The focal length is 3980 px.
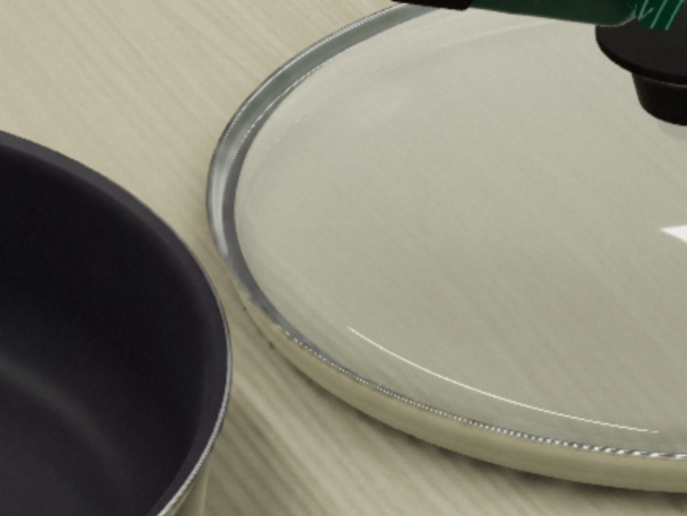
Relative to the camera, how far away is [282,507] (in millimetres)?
1023

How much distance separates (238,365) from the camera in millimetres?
1081

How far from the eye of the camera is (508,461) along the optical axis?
103.4cm

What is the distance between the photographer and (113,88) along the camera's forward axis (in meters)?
1.214

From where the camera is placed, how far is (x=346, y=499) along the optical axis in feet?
3.366

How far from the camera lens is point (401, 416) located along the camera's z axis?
1047mm

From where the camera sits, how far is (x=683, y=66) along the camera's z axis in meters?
1.084

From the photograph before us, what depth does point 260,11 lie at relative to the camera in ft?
4.120
